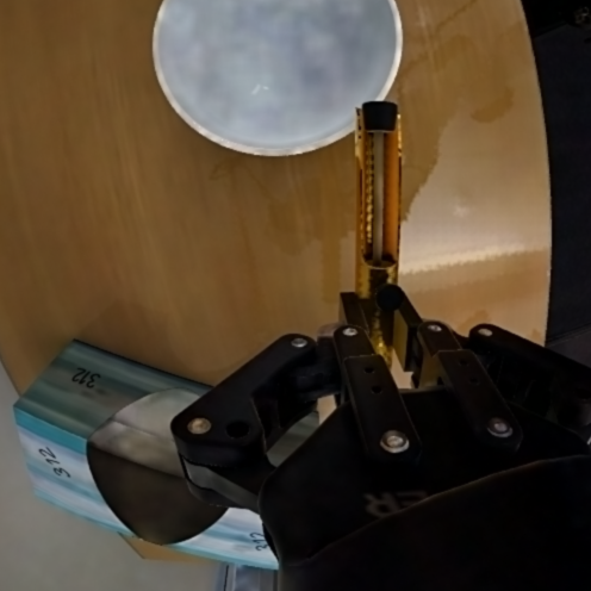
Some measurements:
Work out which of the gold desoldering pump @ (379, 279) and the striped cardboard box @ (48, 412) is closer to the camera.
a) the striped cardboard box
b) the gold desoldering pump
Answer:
b) the gold desoldering pump
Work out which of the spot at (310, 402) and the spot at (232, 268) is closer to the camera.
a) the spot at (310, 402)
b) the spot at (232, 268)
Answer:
a) the spot at (310, 402)
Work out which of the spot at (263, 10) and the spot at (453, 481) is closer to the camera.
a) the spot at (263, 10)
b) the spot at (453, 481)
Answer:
b) the spot at (453, 481)
